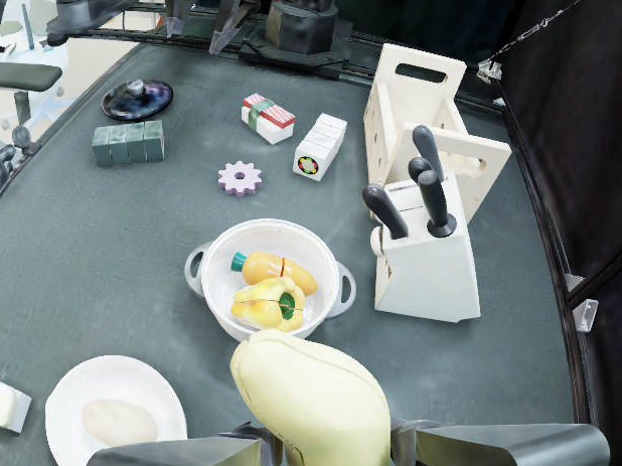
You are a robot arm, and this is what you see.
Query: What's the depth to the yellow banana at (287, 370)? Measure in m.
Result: approximately 0.095 m
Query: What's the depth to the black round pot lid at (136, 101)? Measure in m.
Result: approximately 0.504 m
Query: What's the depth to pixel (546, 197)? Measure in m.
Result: approximately 0.498 m
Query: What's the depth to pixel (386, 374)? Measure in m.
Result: approximately 0.334 m
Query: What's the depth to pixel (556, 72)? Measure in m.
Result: approximately 0.502 m
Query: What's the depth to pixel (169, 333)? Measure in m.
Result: approximately 0.328 m
